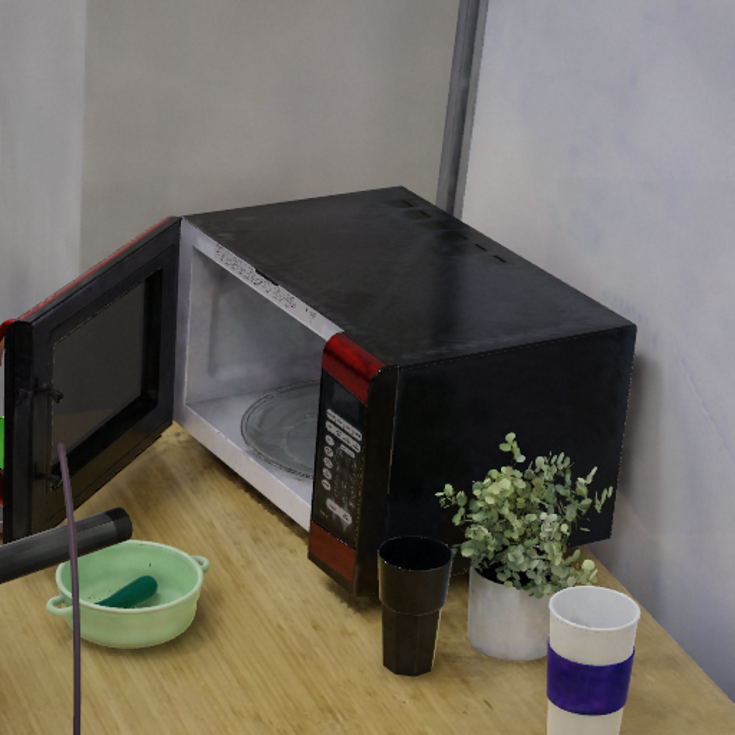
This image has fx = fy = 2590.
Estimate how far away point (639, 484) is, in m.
2.931
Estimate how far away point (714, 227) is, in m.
2.746
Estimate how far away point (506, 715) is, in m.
2.623
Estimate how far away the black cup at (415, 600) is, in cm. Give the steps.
Real span ≈ 14.5 cm
Endpoints: (415, 535), (415, 676)
Apparent span = 676 - 535 = 141 px
Depth = focal length × real span / apparent span = 2590 × 14.5 / 141 = 266.3 cm
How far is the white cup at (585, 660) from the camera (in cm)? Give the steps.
Real span ≈ 8.3 cm
Endpoints: (547, 660), (633, 660)
Apparent span = 633 - 547 = 86 px
Depth = focal length × real span / apparent span = 2590 × 8.3 / 86 = 250.0 cm
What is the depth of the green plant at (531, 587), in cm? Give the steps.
Real span ≈ 19.6 cm
Endpoints: (520, 472), (539, 658)
Apparent span = √((539 - 520)² + (658 - 472)²) = 187 px
Depth = focal length × real span / apparent span = 2590 × 19.6 / 187 = 271.5 cm
